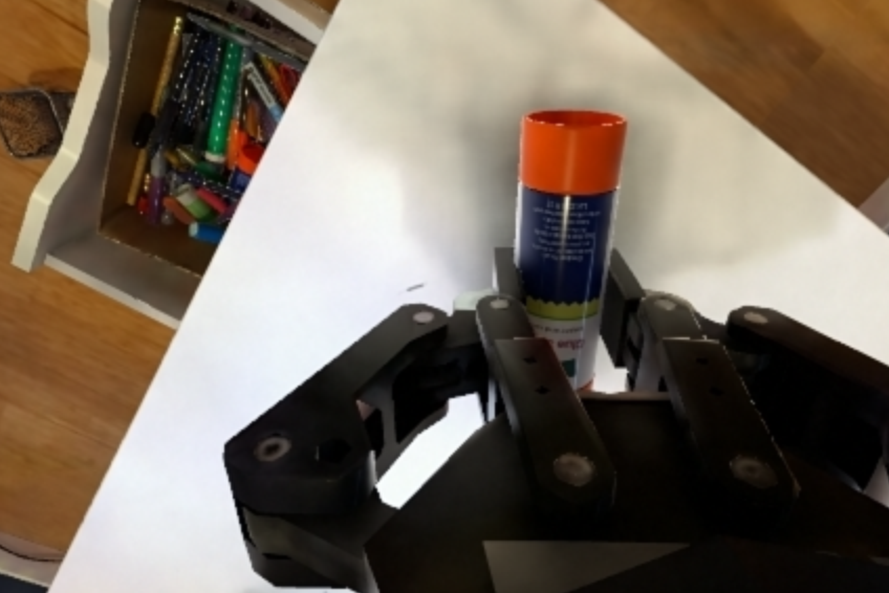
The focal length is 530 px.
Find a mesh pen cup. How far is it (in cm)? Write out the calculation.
Pixel: (59, 114)
Opposite edges: (31, 88), (31, 159)
Size in the image = 159 − 88 = 71 px
Real size ≈ 10.6 cm
Distance = focal length × real size ÷ size in the image = 530 × 10.6 ÷ 71 = 79.1 cm
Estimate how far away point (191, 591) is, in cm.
26.1
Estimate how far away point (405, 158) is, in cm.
16.5
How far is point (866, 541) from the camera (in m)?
0.072
